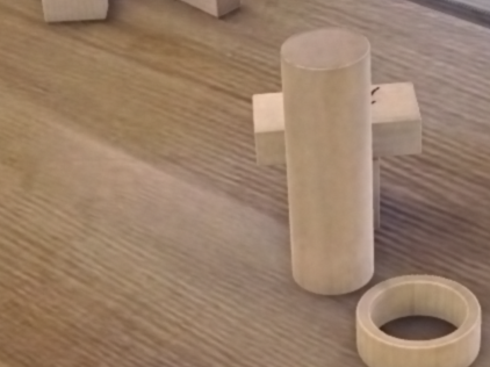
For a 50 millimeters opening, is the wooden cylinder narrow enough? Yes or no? Yes
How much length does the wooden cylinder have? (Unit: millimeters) 96 millimeters
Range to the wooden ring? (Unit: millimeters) 530 millimeters
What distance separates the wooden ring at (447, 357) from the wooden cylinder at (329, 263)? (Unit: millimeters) 63 millimeters
